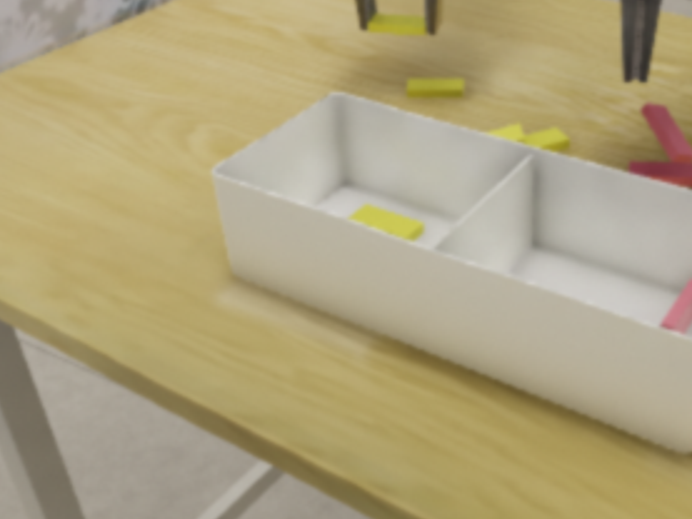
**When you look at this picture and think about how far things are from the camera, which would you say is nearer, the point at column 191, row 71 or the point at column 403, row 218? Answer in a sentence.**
The point at column 403, row 218 is nearer the lens.

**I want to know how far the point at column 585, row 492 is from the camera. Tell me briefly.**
Depth: 43.8 centimeters.

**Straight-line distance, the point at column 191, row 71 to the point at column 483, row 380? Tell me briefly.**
approx 45.7 centimeters

